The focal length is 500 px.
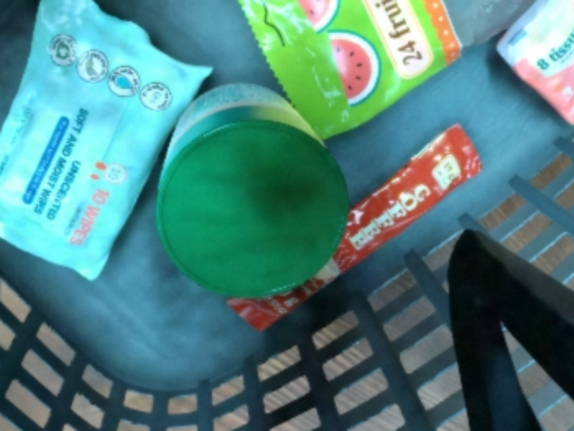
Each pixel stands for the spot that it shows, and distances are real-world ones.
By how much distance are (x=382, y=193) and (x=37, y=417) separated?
0.303 metres

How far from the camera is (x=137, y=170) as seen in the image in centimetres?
22.0

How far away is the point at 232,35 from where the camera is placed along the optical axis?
22.5 centimetres

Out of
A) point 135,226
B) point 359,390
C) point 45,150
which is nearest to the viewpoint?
point 45,150

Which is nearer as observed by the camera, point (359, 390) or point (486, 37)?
point (486, 37)

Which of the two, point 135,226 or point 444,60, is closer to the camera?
point 444,60

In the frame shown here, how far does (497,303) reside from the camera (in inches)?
3.43

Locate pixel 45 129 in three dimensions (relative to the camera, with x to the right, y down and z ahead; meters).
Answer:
(-0.105, -0.036, 0.200)

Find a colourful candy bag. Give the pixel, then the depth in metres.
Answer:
(385,0), 0.198 metres

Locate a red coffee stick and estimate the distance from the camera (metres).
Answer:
(446,153), 0.251 metres

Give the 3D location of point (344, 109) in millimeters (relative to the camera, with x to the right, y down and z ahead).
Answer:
(27, -48, 227)

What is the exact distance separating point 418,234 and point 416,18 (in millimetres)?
120

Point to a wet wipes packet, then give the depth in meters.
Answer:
(66, 140), 0.205 meters

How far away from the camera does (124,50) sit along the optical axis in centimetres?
19.4

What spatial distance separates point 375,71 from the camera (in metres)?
0.215

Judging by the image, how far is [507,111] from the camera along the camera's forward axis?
26.2 cm

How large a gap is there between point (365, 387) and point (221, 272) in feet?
0.753

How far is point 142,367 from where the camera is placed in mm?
288

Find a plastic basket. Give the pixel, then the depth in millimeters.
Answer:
(196,354), 294 millimeters

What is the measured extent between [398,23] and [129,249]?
0.177 metres

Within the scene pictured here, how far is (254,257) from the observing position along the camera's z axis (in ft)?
0.580
